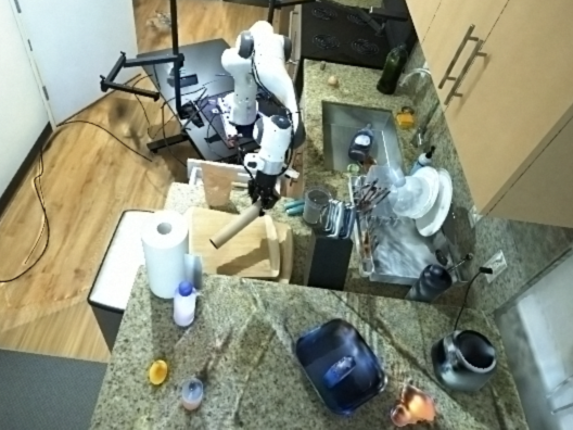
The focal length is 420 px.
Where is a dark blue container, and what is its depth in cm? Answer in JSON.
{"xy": [370, 379], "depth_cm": 120.1}
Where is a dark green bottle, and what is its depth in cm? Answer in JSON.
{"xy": [394, 64], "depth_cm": 220.2}
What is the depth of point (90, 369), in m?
2.051
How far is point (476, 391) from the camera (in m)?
1.220
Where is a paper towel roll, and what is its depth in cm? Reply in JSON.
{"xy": [172, 232], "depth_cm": 112.9}
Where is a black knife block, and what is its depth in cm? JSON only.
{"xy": [323, 267], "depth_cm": 141.4}
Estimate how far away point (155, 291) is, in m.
1.288
